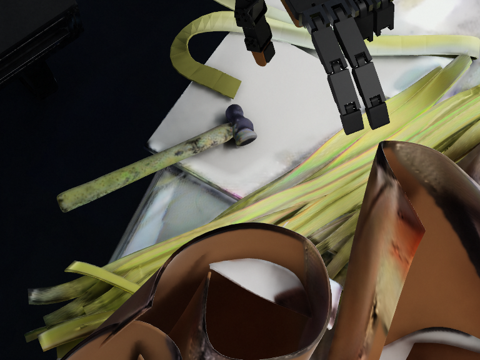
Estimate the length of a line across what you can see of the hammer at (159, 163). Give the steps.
Actual size ≈ 28.6 cm
Opposite edges: (63, 212), (249, 119)
Size in the image = √((249 − 63)² + (212 − 119)²) = 208 px
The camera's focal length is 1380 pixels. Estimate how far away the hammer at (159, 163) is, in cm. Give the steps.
Depth = focal length × actual size ÷ size in the image = 1380 × 28.6 ÷ 208 = 189.8 cm
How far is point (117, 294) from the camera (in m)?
1.856
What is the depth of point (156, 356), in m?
1.596
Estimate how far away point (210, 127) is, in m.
1.952
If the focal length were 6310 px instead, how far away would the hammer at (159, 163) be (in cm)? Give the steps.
Depth = focal length × actual size ÷ size in the image = 6310 × 28.6 ÷ 208 = 867.6 cm
